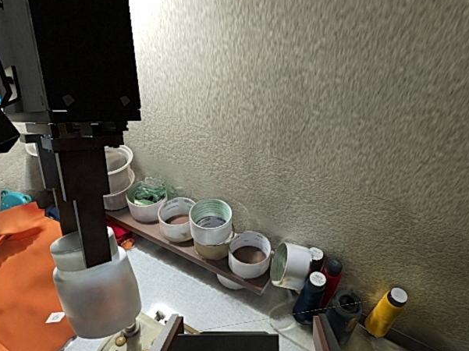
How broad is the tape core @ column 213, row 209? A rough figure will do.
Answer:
3 inches
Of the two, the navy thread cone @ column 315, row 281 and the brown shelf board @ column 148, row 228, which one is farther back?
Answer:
the brown shelf board
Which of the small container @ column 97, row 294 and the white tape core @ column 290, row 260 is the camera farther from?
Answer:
the white tape core
